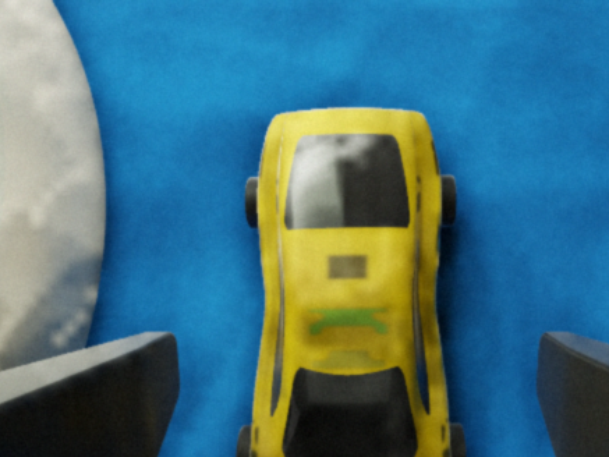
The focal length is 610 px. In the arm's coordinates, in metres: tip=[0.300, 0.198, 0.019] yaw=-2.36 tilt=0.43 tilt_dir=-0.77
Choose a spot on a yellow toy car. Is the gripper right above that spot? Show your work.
Yellow toy car: pixel (368, 177)
Going straight down, the gripper lands at: (359, 368)
Error right in the image ~ 0.002 m
Error up in the image ~ 0.030 m
Image right, in the arm's axes = (cos(yaw), sin(yaw)) = (cos(-2.36), sin(-2.36)) = (-0.710, -0.704)
Image up, in the arm's axes = (-sin(yaw), cos(yaw)) = (0.704, -0.710)
Move = error right * image right + error up * image up = 0.002 * (-0.710, -0.704) + 0.030 * (0.704, -0.710) = (0.020, -0.023) m
Target = tip + move = (0.300, 0.198) + (0.020, -0.023) = (0.320, 0.175) m
Length of the move = sqrt(0.020**2 + (-0.023)**2) = 0.030 m
Lined up (within 0.02 m)? 0.030 >= 0.02, so no
